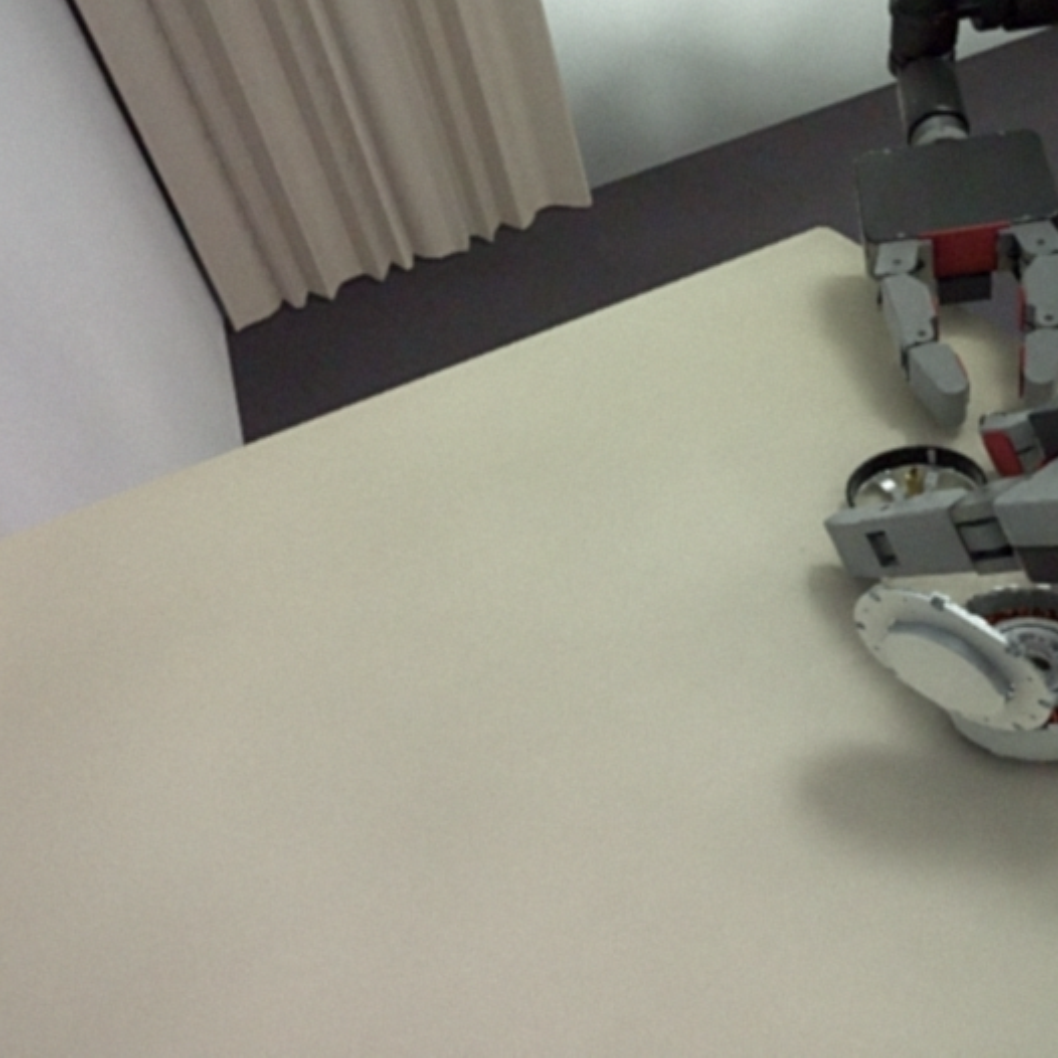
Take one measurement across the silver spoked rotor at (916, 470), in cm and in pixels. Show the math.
True size ≈ 8.0 cm
Edge pixels: (847, 482), (975, 461)
Size in pixels = √((975 - 847)² + (482 - 461)²) = 130 px
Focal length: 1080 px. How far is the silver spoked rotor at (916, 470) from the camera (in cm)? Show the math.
Distance = focal length × true size / size in pixels = 1080 × 8.0 / 130 = 66.5 cm
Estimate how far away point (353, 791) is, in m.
0.593
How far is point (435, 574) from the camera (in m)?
0.732
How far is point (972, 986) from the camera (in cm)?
44.3
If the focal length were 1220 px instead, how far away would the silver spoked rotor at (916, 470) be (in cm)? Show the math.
Distance = focal length × true size / size in pixels = 1220 × 8.0 / 130 = 75.1 cm
